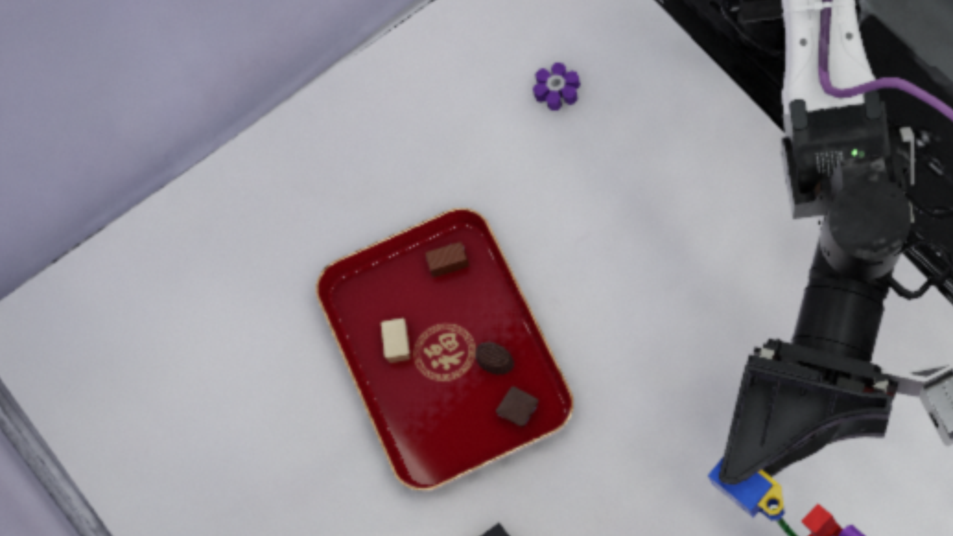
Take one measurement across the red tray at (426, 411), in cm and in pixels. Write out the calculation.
True size: about 16.9 cm
Opposite edges: (356, 388), (530, 307)
Size in the image = sqrt((530 - 356)^2 + (388 - 307)^2) = 192 px
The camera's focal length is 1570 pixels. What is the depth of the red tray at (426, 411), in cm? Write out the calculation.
Distance = focal length * true size / size in the image = 1570 * 16.9 / 192 = 138.2 cm
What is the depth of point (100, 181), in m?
1.435
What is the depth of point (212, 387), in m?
1.407
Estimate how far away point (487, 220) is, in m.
1.457
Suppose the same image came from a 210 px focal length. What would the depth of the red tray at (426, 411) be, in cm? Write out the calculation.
Distance = focal length * true size / size in the image = 210 * 16.9 / 192 = 18.5 cm
